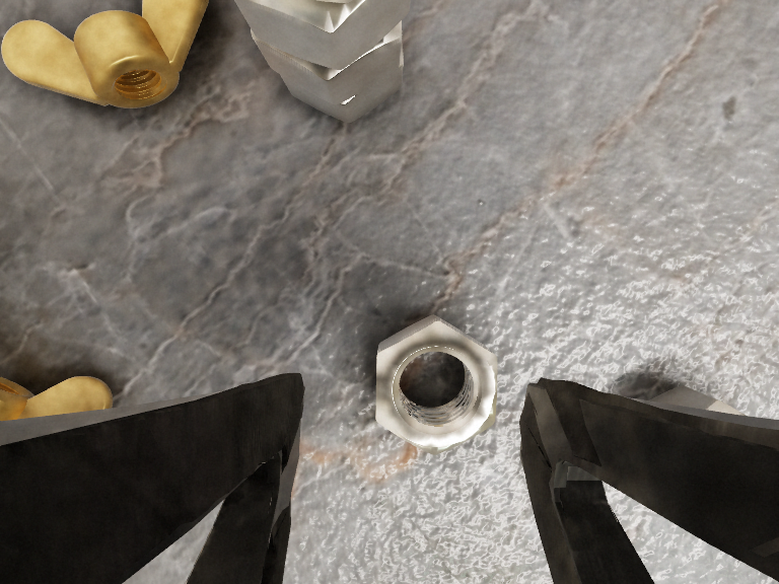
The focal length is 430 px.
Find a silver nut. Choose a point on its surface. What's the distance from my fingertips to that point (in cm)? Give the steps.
Where the fingertips would meet: pixel (415, 426), depth ≈ 7.1 cm
Silver nut: pixel (457, 418), depth ≈ 8.5 cm
Forward = object depth - fingertip depth = 8.5 - 7.1 = 1.4 cm
Right of the fingertips ≈ 0.9 cm
Down from the fingertips ≈ 0.3 cm
Straight-line distance = sqrt(forward^2 + right^2 + down^2) = sqrt(1.4^2 + 0.9^2 + 0.3^2) = 1.7 cm
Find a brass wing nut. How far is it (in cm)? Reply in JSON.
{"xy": [153, 53], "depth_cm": 7.9}
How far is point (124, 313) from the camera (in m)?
0.095
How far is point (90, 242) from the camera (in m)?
0.094
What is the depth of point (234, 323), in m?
0.095
